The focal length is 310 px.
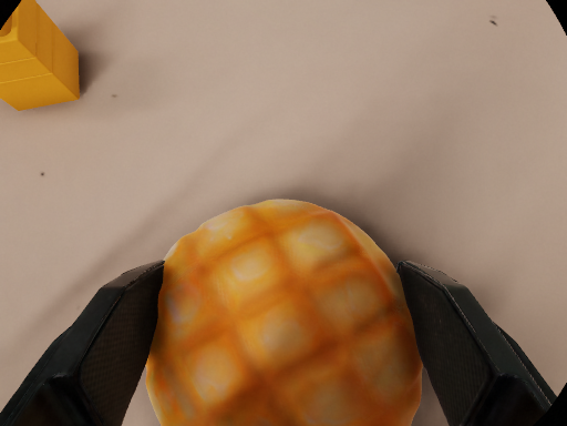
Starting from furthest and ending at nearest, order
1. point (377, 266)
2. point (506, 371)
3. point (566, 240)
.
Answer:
1. point (566, 240)
2. point (377, 266)
3. point (506, 371)

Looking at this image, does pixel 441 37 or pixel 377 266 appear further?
pixel 441 37

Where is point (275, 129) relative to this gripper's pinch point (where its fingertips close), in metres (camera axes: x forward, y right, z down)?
(0.039, -0.004, -0.060)

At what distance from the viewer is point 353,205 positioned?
14.3 cm

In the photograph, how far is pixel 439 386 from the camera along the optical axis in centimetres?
8.5

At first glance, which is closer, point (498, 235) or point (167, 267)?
point (167, 267)

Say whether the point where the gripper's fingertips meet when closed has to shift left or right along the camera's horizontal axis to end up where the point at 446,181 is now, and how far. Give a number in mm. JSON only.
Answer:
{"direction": "right", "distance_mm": 76}

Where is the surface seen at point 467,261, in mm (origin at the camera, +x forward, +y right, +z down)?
(135, 80, 21)

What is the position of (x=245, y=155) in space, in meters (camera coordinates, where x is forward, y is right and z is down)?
(0.151, -0.018, -0.028)

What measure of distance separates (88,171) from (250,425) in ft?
0.434

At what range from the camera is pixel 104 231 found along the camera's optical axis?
14.2 centimetres

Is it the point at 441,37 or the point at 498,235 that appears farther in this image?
the point at 441,37

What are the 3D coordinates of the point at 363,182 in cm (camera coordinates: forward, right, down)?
(14.6, 3.8, -1.4)

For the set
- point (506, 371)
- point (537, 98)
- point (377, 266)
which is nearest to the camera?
point (506, 371)

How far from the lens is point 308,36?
170 mm

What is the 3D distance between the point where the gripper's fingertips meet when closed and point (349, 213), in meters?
0.044

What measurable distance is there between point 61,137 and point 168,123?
54 mm

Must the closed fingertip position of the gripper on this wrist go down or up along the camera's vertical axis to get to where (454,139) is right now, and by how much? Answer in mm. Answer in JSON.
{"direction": "up", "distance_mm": 54}

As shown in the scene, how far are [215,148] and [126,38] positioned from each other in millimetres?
86

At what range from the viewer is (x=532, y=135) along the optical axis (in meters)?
0.151

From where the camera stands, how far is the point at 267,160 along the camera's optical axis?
0.492 feet

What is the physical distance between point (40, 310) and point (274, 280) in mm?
109

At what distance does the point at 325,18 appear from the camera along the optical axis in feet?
0.569

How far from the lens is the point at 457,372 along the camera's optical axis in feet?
0.249

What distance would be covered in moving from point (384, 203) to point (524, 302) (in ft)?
0.227

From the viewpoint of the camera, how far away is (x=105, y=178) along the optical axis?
0.489 feet
